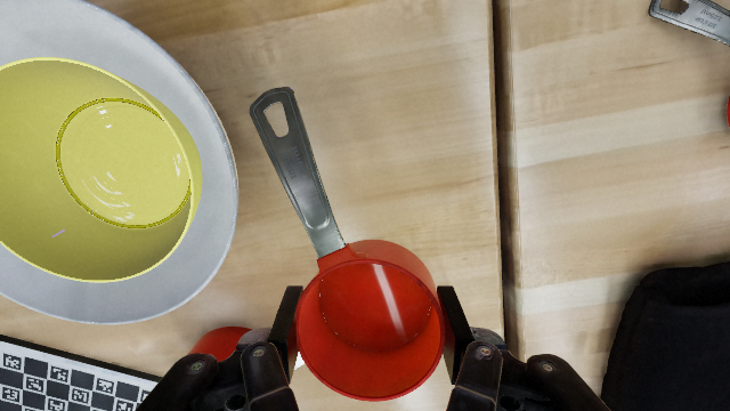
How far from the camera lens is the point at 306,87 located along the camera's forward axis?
22.7 cm

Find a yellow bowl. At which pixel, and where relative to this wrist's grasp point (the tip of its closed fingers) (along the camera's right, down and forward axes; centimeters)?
[123,180], offset (-15.8, -6.1, 5.1)

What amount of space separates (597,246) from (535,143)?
10.2cm

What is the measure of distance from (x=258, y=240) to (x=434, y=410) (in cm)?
23.4

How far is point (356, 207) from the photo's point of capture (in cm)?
25.5

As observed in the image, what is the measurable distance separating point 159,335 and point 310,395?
14.7 cm

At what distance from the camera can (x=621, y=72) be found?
0.23 metres

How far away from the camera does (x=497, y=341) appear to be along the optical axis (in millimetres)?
124

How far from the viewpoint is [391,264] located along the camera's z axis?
130mm

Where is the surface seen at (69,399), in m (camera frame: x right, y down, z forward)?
(-0.273, 0.179, 0.308)

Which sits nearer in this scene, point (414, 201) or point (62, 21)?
point (62, 21)

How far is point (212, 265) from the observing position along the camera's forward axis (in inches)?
7.52

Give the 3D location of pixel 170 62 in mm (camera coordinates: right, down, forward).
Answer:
(-89, -66, 153)

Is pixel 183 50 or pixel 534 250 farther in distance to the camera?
pixel 534 250

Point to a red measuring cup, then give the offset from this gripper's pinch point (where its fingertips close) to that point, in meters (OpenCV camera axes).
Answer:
[351,324], offset (-0.009, 0.015, 0.005)

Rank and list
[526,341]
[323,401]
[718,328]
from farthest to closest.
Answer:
[323,401] > [526,341] > [718,328]

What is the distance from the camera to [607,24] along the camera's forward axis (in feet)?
0.71

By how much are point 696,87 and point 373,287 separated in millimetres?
261

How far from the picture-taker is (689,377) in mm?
252
